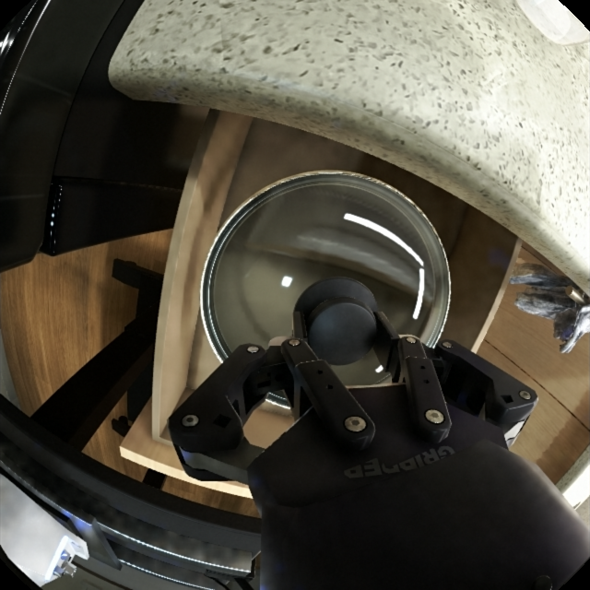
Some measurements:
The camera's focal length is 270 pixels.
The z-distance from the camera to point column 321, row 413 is 7.7 cm.
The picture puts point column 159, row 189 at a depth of 18.9 cm.
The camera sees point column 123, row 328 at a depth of 104.2 cm.
